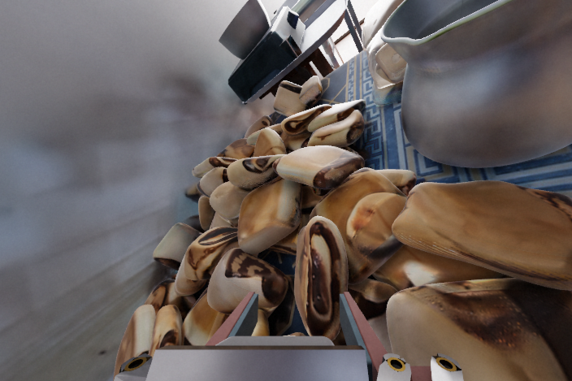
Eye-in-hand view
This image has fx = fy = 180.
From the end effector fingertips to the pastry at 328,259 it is 44 mm.
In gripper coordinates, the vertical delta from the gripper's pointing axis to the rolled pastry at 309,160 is 142 mm up.
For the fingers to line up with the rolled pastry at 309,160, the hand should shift 9 mm to the right.
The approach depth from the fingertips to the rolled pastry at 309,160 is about 118 mm.
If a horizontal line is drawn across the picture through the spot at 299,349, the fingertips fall above it.
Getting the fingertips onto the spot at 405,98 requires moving 119 mm to the right, 197 mm up and 51 mm forward.
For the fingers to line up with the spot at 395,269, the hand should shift 101 mm to the right.
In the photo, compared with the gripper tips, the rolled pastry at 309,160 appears higher.
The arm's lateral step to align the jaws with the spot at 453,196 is 142 mm to the right.
